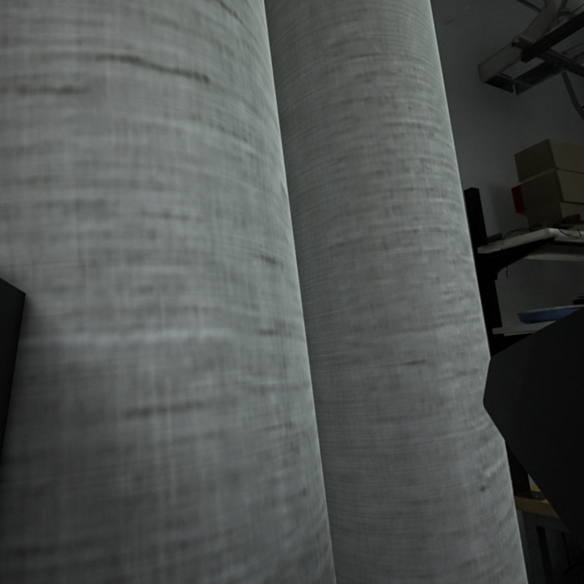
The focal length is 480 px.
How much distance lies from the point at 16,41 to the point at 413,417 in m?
0.133

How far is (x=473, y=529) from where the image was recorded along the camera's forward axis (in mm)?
145

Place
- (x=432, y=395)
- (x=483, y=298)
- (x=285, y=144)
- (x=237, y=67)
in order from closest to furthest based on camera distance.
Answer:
(x=237, y=67)
(x=432, y=395)
(x=285, y=144)
(x=483, y=298)

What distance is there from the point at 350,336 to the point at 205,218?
3.64 inches

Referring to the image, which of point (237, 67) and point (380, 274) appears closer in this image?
point (237, 67)

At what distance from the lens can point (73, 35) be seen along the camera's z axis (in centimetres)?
6.9

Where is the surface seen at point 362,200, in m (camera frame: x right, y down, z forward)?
(0.023, -0.030, 0.156)

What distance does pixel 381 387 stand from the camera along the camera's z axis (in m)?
0.150

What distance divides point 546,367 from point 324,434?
98 mm

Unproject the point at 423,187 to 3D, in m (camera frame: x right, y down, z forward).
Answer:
(0.044, -0.035, 0.159)

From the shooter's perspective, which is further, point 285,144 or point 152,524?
point 285,144

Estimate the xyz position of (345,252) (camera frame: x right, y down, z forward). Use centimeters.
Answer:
(1.8, -1.3, 15.7)

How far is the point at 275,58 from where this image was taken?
180 mm

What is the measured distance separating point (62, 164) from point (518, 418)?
84mm

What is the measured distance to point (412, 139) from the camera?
16.0cm

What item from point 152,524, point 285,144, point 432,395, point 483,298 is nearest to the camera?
point 152,524

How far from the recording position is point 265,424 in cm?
7.2

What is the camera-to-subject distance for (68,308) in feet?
0.202

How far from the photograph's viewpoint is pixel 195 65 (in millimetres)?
77

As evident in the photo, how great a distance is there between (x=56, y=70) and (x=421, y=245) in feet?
0.383

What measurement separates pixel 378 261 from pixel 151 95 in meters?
0.097

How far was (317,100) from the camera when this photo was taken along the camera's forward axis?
165mm

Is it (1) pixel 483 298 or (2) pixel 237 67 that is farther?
(1) pixel 483 298
